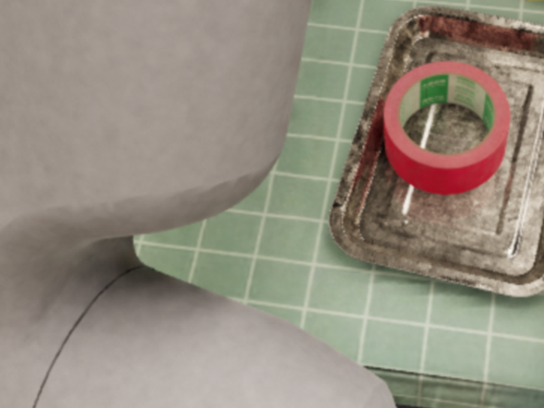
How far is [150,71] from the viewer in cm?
31.1

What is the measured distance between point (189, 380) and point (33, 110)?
0.113 metres

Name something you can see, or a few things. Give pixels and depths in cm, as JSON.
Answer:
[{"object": "tray", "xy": [522, 237], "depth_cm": 82.2}, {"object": "red tape", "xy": [439, 75], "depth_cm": 85.1}]

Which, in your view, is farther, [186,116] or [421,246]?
[421,246]

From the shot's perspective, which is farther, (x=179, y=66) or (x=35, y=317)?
(x=35, y=317)

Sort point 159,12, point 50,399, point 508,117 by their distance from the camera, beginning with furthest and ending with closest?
point 508,117 → point 50,399 → point 159,12

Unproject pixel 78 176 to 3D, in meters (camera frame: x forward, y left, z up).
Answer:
(0.328, 0.060, 0.009)

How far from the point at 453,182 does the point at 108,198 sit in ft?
1.750

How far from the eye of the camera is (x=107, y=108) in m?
0.316

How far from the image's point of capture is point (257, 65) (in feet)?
1.070

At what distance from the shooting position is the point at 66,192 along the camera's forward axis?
1.087 ft

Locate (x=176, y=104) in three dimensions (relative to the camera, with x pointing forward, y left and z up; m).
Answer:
(0.318, 0.029, 0.030)

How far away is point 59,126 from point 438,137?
589 mm

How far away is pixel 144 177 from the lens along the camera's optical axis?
32.8cm

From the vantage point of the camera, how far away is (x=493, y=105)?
829mm

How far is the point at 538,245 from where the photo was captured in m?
0.817

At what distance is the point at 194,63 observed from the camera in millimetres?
313
